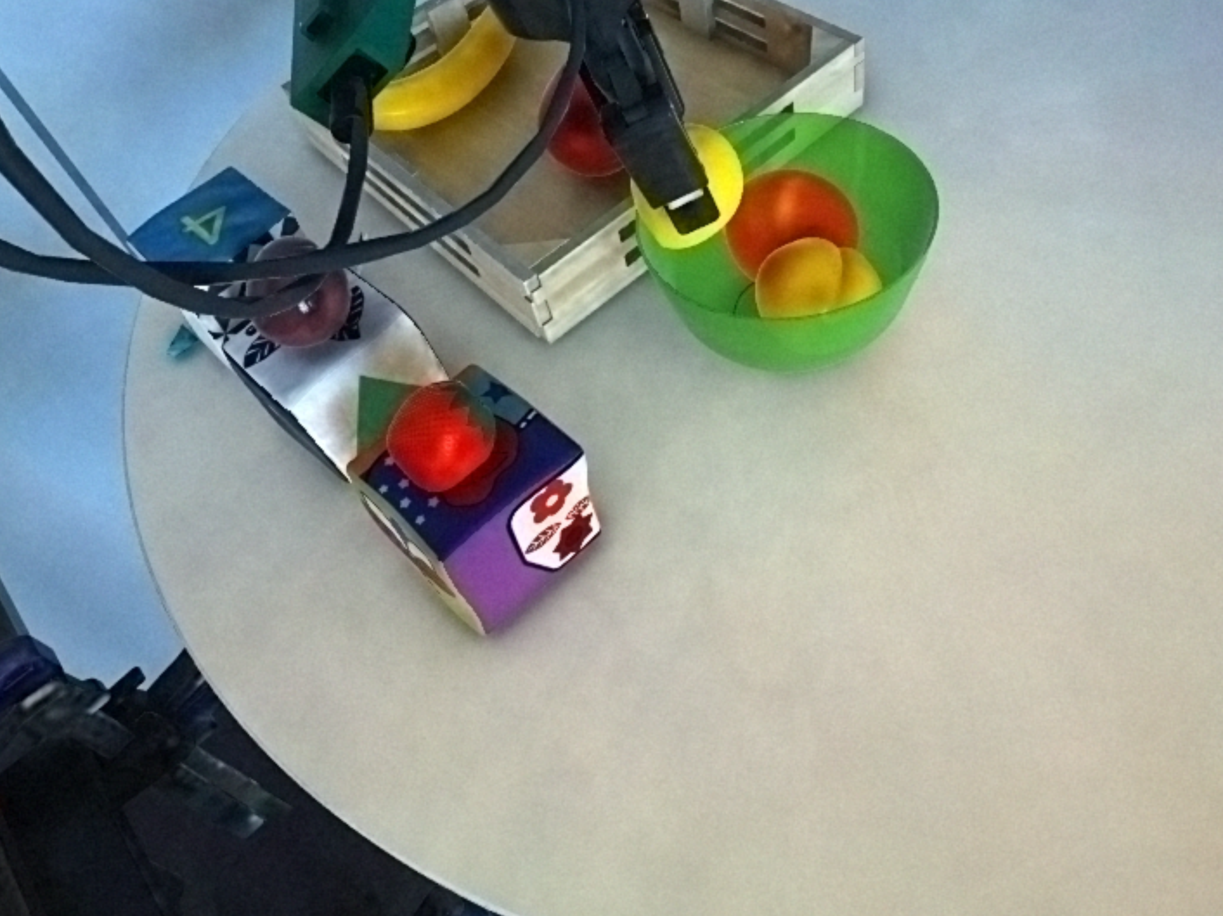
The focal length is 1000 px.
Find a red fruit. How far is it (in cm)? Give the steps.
Pixel: (435, 435)
Edge pixels: (403, 472), (477, 398)
Apparent size = √((477 − 403)² + (472 − 398)²) = 105 px
Physical size ≈ 4.5 cm
Depth = focal length × physical size ÷ apparent size = 1000 × 4.5 ÷ 105 = 42.9 cm
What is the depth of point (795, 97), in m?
0.63
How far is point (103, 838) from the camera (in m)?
0.52
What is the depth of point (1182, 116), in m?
0.63
